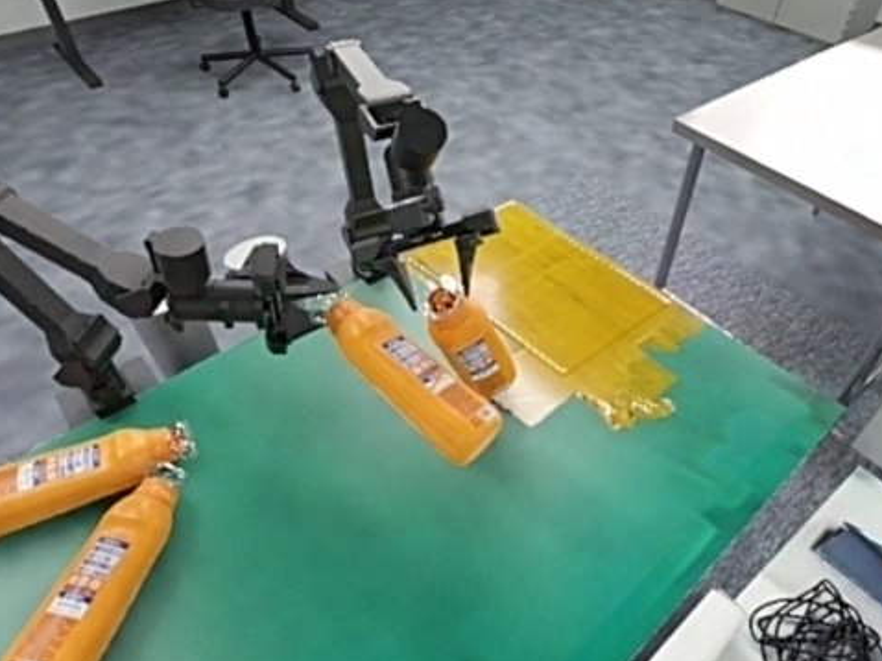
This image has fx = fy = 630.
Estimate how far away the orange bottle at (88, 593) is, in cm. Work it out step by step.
True size ≈ 9.0 cm
Endpoints: (62, 575), (123, 618)
Apparent size = √((123 − 62)² + (618 − 575)²) = 75 px
Distance = focal length × true size ÷ apparent size = 630 × 9.0 ÷ 75 = 75.6 cm
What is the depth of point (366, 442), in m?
0.980
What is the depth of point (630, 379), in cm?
108.0
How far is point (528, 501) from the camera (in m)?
0.916
